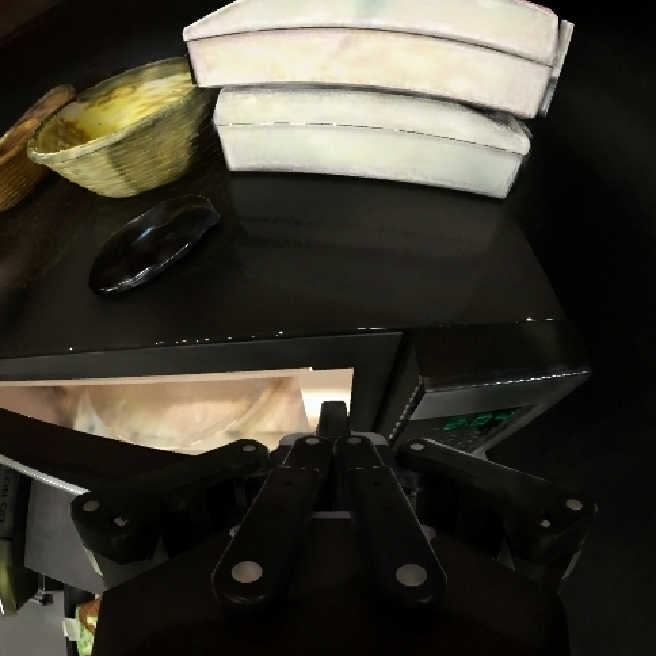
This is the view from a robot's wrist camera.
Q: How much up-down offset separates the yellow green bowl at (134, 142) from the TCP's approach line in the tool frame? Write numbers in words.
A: Fifteen centimetres up
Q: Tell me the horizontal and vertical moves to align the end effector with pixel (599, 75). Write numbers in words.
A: Twenty-one centimetres right, then twenty-four centimetres up
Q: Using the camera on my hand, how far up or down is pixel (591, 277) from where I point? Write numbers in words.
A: Seven centimetres up
